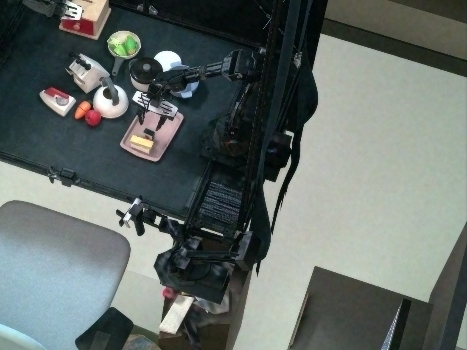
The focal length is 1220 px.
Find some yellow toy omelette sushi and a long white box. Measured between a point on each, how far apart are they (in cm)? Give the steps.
Yellow toy omelette sushi: pixel (148, 146), depth: about 407.7 cm
Long white box: pixel (180, 303), depth: about 397.2 cm
Gap in the image plane: about 52.5 cm
Depth gap = 407.7 - 397.2 = 10.5 cm
Total distance = sqrt(gap in the image plane^2 + depth gap^2) = sqrt(52.5^2 + 10.5^2) = 53.5 cm
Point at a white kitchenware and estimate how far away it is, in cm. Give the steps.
Pixel: (103, 99)
Edge pixels: (95, 93), (128, 104)
Apparent size = sqrt((128 - 95)^2 + (104 - 93)^2) = 35 px
Actual size: about 11.9 cm
Distance from the camera = focal length * actual size / apparent size = 1220 * 11.9 / 35 = 414.8 cm
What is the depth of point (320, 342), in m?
3.54
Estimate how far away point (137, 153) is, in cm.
408.6
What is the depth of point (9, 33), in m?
4.32
